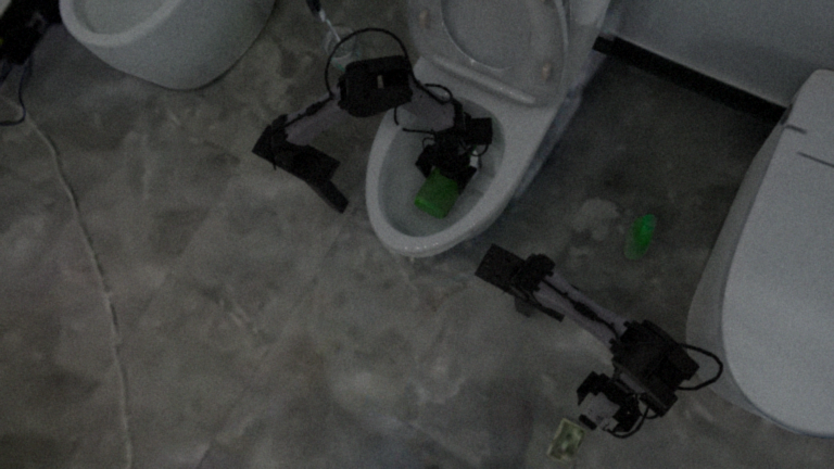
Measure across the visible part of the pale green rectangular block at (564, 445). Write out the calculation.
True span ≈ 10.3 cm
Opposite edges: (557, 463), (575, 424)
Apparent span = sqrt((575 - 557)^2 + (463 - 424)^2) = 43 px
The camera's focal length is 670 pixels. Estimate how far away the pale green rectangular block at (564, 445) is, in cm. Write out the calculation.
Distance = focal length * true span / apparent span = 670 * 10.3 / 43 = 160.5 cm
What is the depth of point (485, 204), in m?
1.505
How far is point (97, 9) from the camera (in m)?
1.916
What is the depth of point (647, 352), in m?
1.105
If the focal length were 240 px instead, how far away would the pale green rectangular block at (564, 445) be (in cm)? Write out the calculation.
Distance = focal length * true span / apparent span = 240 * 10.3 / 43 = 57.5 cm
